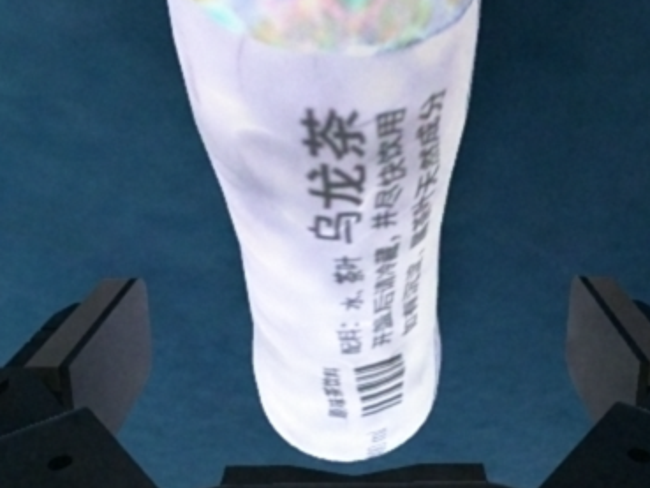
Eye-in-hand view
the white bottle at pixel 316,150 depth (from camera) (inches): 5.3
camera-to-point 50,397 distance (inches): 4.0
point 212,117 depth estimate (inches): 5.6
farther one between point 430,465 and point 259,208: point 259,208
